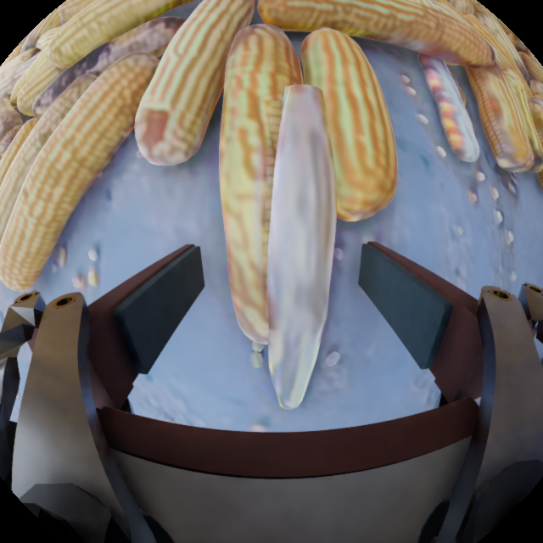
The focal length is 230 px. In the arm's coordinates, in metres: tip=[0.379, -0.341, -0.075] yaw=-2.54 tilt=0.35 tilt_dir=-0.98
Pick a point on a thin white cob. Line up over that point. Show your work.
Thin white cob: at (444, 90)
Spot straight below the gripper: (280, 260)
Offset right in the image ≈ 0.133 m
Offset up in the image ≈ 0.133 m
Image right, in the arm's axes = (cos(yaw), sin(yaw)) = (cos(-2.54), sin(-2.54)) = (-0.824, -0.566)
Image up, in the arm's axes = (-sin(yaw), cos(yaw)) = (0.566, -0.824)
Move = offset right × image right + offset up × image up = 0.133 × (-0.824, -0.566) + 0.133 × (0.566, -0.824) = (-0.034, -0.185) m
Target = tip + move = (0.379, -0.341) + (-0.034, -0.185) = (0.345, -0.526) m
Distance to move = √((-0.034)² + (-0.185)²) = 0.188 m
Already lined up (within 0.02 m)? 0.188 ≥ 0.02, so no
